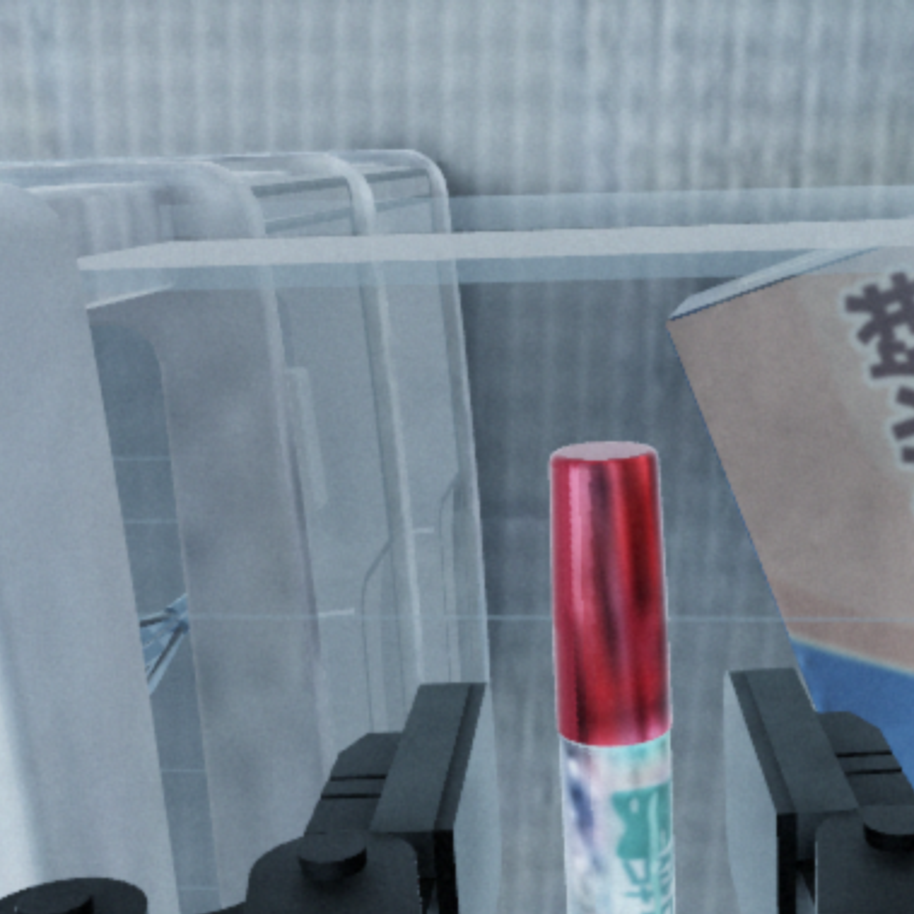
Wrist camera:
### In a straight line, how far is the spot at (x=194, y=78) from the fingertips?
about 0.257m

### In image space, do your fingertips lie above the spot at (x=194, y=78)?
no

